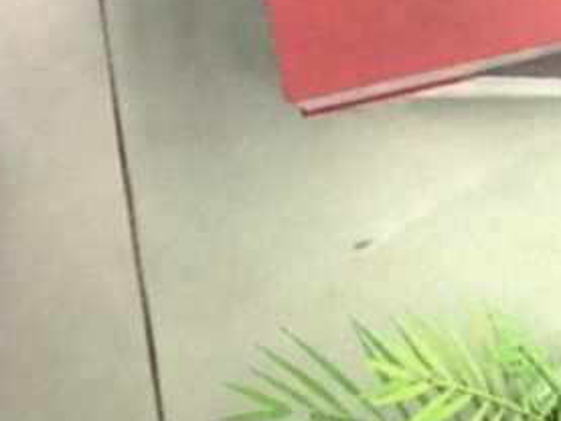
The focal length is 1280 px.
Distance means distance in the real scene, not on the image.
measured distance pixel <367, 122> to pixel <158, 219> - 0.134 metres
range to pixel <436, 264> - 0.696 metres
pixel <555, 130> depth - 0.687 metres
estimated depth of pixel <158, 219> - 0.740 metres
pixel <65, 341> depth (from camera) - 0.747 metres
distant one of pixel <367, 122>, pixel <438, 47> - pixel <367, 122>
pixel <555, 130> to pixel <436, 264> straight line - 0.097 metres
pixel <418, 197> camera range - 0.702 metres
